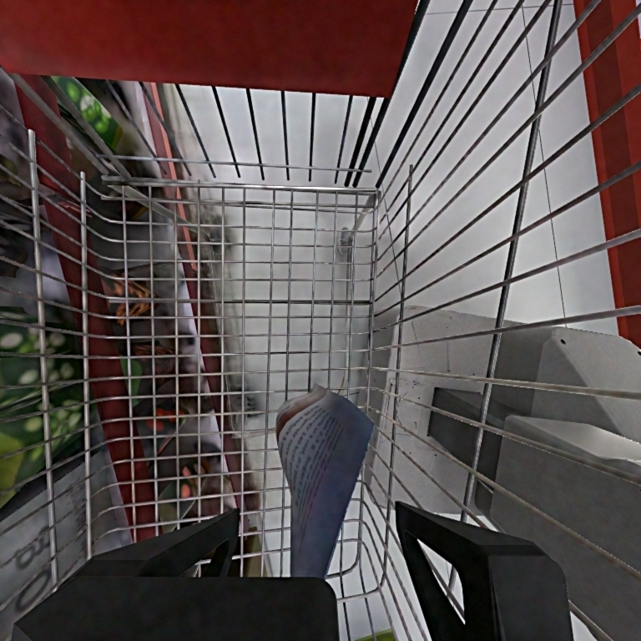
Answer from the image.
Please report how much more distance separates the camera from the spot at pixel 438,359 than from the wire shopping cart @ 65,44. Report lengths in centimeters. Round it.
=> 42 cm
how far away is the spot at pixel 406,73 from the camera in this shot
Report lengths in centimeters. Round it.
=> 78 cm
Compute the depth of the spot at pixel 229,195 in camera coordinates. Report lengths in centimeters. Round it.
=> 74 cm
Is the camera more than 130 cm away from the spot at pixel 485,507? (Y/N)
=> N
